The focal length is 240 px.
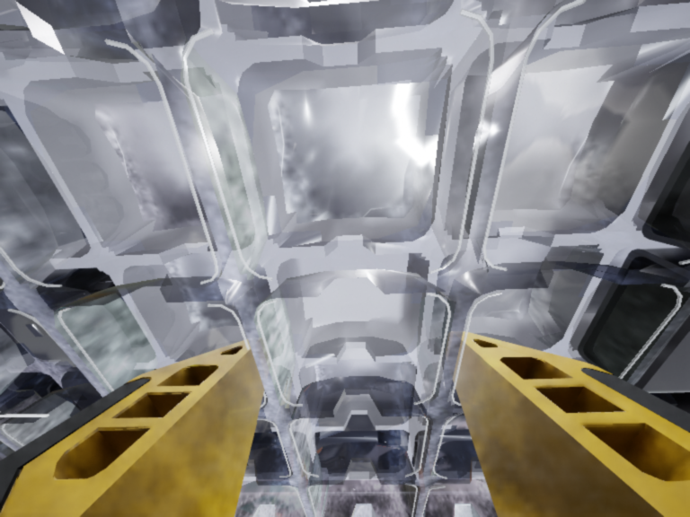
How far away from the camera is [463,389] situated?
8.0 cm

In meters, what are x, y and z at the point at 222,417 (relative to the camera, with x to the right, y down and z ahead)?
(-0.033, 0.043, 0.063)

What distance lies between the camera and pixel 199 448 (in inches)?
2.16

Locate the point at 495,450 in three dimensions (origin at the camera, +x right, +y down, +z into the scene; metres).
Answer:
(0.040, 0.051, 0.063)

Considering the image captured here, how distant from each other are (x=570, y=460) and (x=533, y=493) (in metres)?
0.018

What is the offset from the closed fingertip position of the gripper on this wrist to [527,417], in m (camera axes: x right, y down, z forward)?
(0.035, 0.000, -0.041)

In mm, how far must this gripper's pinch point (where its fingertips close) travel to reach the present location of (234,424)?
45

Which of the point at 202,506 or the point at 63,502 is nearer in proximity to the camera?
the point at 63,502

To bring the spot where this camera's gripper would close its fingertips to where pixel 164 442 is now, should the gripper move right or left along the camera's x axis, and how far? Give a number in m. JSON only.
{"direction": "left", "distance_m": 0.038}

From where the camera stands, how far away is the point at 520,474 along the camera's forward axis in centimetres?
5.4

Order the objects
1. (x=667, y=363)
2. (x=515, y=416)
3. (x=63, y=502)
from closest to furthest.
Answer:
(x=63, y=502)
(x=515, y=416)
(x=667, y=363)

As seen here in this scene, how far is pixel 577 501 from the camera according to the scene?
0.132ft

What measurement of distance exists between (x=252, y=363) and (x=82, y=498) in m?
0.048

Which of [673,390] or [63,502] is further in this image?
[673,390]

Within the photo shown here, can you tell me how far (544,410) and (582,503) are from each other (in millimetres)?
13

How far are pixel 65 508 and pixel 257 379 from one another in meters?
0.053

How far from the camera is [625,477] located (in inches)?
1.31

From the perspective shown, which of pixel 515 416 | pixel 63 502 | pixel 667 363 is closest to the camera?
pixel 63 502

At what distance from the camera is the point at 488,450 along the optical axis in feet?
0.219

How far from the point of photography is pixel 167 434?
4.6 cm

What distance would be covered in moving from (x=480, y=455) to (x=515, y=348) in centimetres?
3.4

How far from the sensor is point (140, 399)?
56 millimetres

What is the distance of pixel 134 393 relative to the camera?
0.191 ft

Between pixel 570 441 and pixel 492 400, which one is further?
pixel 492 400

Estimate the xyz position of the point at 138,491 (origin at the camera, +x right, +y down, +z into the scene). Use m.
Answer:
(-0.035, 0.040, 0.040)
